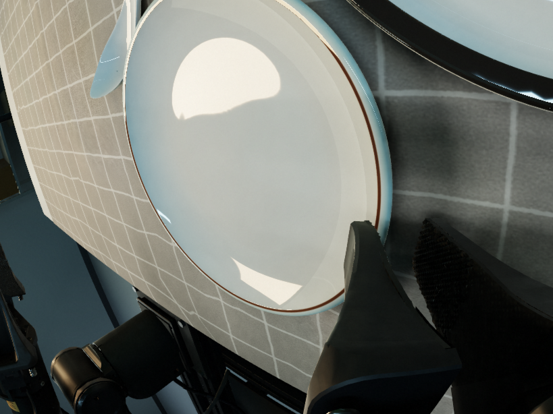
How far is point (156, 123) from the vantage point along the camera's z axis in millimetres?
214

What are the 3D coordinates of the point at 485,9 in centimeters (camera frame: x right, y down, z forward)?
(6.2, -5.7, 8.1)

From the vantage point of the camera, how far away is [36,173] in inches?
23.49

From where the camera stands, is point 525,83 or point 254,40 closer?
point 525,83

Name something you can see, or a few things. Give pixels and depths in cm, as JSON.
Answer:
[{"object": "plain white plate", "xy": [229, 116], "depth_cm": 17.3}]

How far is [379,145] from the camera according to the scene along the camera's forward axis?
4.46 inches

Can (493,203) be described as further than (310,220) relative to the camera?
No

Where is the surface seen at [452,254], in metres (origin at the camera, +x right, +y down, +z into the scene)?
(0.054, 0.015, 0.100)

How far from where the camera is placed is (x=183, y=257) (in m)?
0.285

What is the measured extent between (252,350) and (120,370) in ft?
0.571

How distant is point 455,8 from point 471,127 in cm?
4.1

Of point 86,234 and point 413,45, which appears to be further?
point 86,234

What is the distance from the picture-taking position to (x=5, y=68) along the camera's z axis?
524mm

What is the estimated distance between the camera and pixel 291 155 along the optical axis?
0.158 meters

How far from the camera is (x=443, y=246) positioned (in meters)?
0.105

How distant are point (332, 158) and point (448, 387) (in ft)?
0.345

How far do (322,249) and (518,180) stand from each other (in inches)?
3.64

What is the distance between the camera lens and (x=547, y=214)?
3.98 inches
